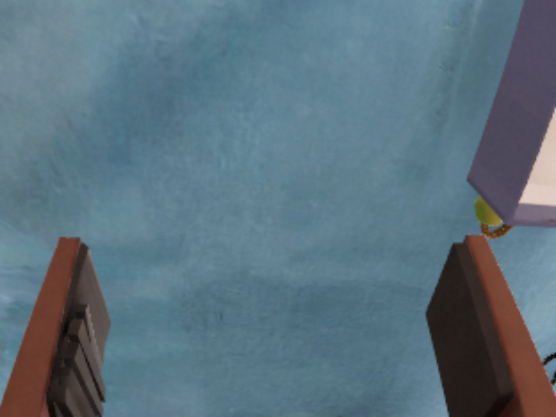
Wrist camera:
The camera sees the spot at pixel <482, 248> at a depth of 115 mm.
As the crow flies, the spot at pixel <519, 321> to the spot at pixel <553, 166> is 142 mm.
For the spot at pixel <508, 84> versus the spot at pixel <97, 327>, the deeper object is the spot at pixel <508, 84>.
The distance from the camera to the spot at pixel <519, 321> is 102 mm.
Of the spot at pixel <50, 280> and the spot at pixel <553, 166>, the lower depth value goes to the spot at pixel <50, 280>.
